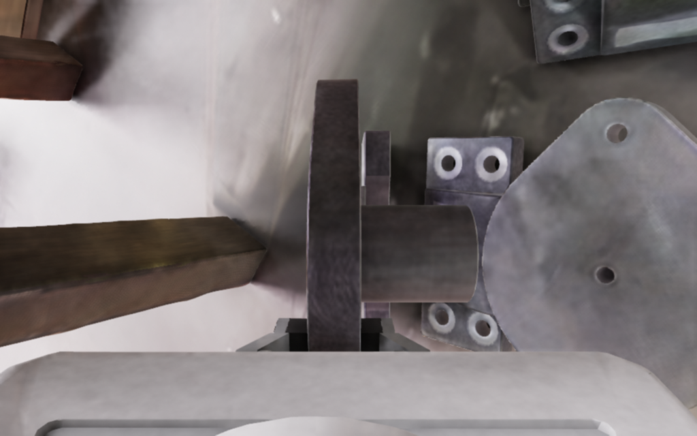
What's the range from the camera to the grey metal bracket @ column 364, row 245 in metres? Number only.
0.229
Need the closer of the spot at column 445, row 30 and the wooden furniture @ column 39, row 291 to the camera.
wooden furniture @ column 39, row 291
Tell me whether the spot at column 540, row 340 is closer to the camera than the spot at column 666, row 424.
Nope.
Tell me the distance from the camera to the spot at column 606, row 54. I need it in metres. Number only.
0.299
